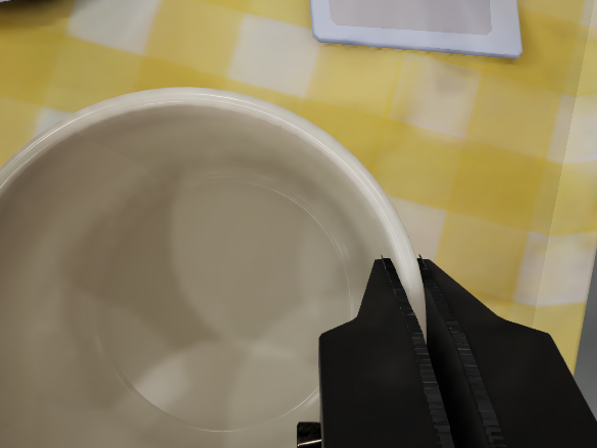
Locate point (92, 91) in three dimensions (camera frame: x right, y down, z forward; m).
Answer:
(-0.075, -0.048, 0.232)

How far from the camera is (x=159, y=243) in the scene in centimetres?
18.4

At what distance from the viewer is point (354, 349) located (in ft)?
0.263

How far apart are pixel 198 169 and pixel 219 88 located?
0.060 m

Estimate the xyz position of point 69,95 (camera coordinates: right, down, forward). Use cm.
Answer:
(-8.3, -4.7, 23.2)

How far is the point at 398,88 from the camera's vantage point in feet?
0.774

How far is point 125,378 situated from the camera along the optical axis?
0.594 ft

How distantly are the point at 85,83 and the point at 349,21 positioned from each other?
99 mm

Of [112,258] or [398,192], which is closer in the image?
[112,258]

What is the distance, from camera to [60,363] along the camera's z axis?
0.160 m

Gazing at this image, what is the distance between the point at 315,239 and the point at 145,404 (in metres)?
0.067

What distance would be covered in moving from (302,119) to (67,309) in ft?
0.339

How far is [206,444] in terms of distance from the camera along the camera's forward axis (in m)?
0.178

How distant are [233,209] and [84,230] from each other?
42mm

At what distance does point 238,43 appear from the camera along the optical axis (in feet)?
0.773

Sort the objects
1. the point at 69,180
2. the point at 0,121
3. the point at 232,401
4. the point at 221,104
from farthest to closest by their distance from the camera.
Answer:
the point at 0,121, the point at 232,401, the point at 69,180, the point at 221,104

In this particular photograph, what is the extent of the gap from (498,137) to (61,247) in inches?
6.27

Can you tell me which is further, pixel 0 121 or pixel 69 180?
pixel 0 121

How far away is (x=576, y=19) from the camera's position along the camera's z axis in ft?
0.789

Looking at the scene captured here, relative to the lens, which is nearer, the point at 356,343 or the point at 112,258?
the point at 356,343

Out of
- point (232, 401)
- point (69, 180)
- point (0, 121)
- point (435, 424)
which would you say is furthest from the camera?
point (0, 121)

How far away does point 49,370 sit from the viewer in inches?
5.87

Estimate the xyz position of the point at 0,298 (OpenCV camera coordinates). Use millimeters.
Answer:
(-56, 14, 120)
